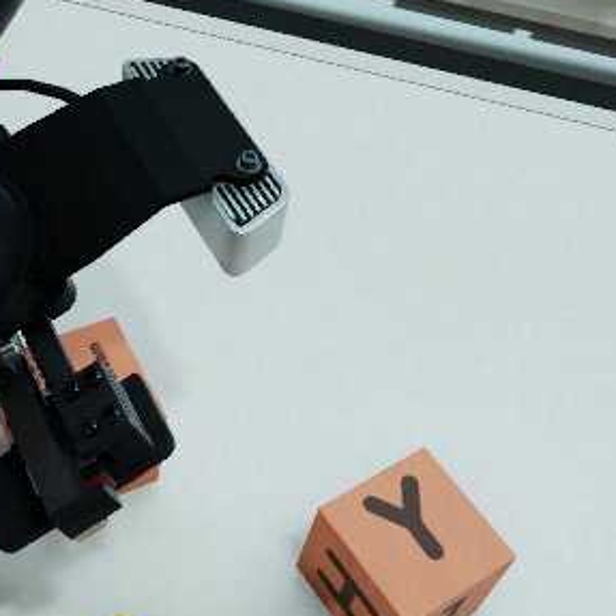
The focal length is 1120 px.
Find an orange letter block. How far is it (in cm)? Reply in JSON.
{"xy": [376, 567], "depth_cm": 38.0}
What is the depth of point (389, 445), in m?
0.47
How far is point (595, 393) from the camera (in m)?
0.49
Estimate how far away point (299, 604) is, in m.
0.42
